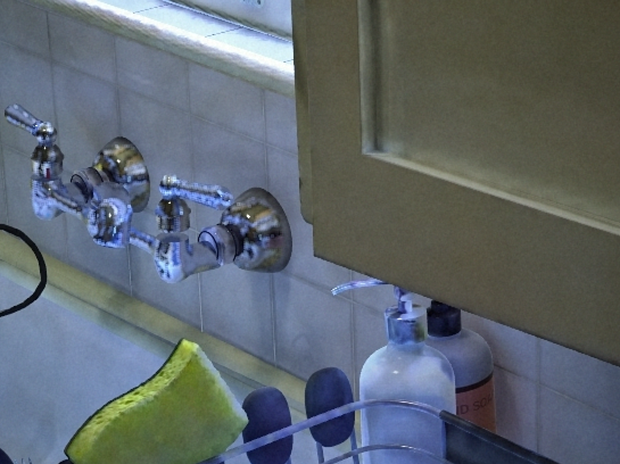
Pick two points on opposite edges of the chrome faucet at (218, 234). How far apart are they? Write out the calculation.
Actual size ~ 13.4 cm
Edge pixels: (132, 243), (289, 227)
Size in pixels = sqrt((289 - 132)**2 + (243 - 227)**2) = 158 px
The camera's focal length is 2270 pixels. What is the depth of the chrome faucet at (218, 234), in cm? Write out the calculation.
Distance = focal length * actual size / size in pixels = 2270 * 13.4 / 158 = 192.5 cm
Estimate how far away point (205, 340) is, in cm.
204.2
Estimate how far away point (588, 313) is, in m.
1.141
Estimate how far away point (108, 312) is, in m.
2.144
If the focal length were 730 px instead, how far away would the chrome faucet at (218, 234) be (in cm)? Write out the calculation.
Distance = focal length * actual size / size in pixels = 730 * 13.4 / 158 = 61.9 cm
